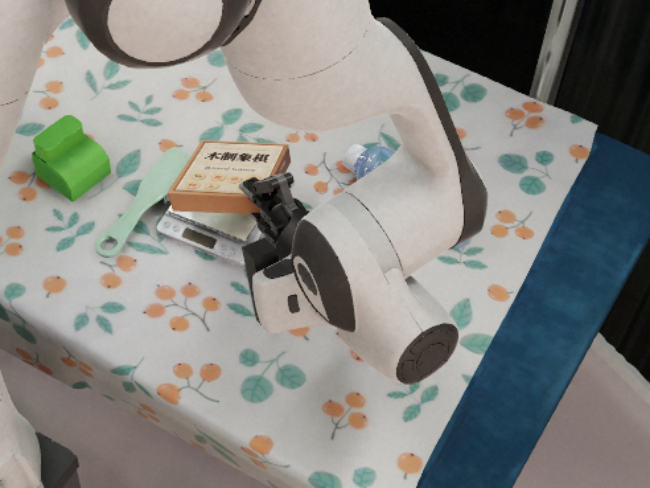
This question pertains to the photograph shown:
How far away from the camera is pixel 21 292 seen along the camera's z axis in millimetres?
1286

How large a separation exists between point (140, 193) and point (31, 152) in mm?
156

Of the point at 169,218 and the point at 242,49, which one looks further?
the point at 169,218

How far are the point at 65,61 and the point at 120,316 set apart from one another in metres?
0.402

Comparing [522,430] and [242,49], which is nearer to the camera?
[242,49]

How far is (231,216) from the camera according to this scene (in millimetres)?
1347

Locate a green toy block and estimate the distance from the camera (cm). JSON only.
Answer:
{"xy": [72, 155], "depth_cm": 136.2}

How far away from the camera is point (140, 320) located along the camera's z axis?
1275 mm

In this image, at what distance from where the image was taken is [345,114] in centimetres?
85.6

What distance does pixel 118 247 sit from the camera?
1.323 metres

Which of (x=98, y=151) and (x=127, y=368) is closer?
(x=127, y=368)

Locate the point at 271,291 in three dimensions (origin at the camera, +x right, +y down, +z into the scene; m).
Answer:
(-0.050, 0.045, 1.115)

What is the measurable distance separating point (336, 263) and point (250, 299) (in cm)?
32.4

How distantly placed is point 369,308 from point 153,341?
33.4 cm

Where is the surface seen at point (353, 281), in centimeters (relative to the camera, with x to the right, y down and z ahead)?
(2.4, 3.1, 99.8)

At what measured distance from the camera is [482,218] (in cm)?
103.9

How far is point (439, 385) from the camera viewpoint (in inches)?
49.19

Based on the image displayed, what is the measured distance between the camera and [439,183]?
3.311 ft
